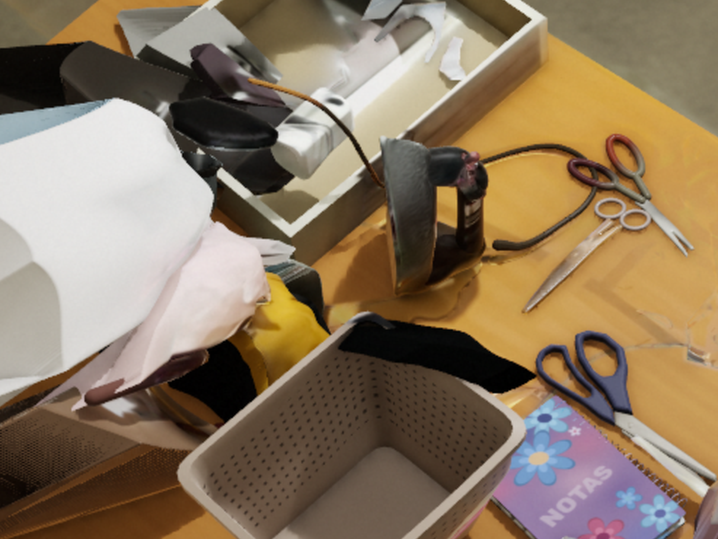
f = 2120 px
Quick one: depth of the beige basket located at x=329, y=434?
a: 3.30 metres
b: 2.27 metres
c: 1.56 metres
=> b: 2.27 metres
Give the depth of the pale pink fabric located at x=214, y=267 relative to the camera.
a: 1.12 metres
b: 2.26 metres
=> b: 2.26 metres
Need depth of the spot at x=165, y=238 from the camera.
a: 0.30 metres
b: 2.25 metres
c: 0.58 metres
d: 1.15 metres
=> b: 2.25 metres
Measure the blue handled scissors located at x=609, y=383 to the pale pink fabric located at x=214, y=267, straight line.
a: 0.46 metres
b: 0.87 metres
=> a: 0.46 metres
